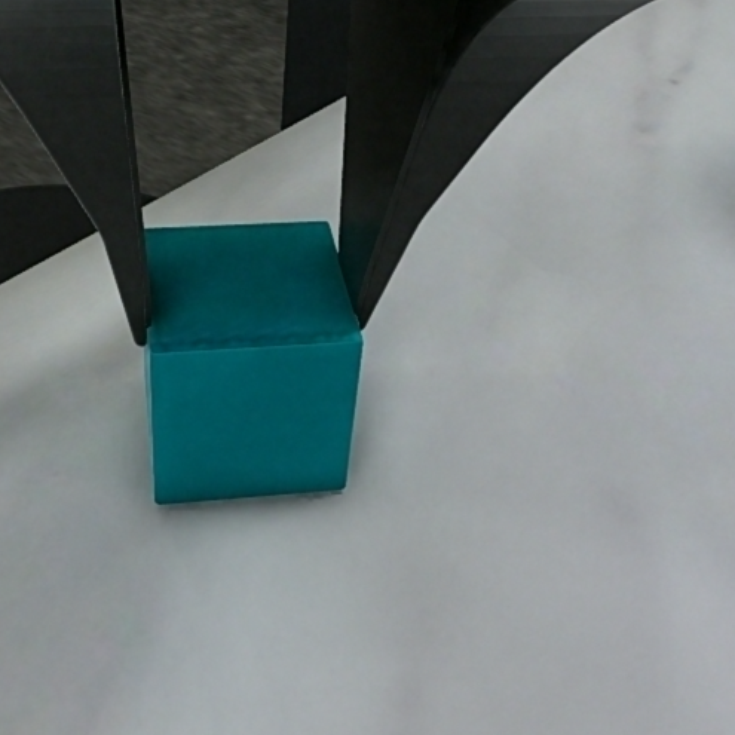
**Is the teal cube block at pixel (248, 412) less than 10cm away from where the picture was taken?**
No.

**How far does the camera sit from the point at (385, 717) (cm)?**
20.9cm.

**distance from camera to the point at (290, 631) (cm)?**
22.0cm.

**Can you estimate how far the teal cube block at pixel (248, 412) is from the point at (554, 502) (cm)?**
7.0cm.

